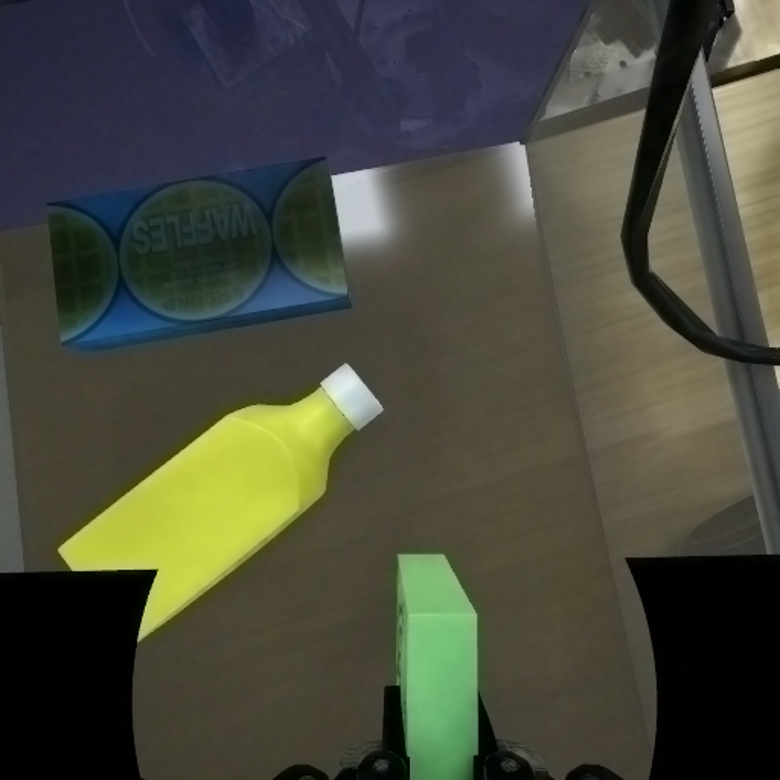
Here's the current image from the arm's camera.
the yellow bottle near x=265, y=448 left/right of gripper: Left
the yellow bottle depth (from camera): 19 cm
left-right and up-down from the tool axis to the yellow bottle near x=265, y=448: Left by 6 cm / up by 9 cm
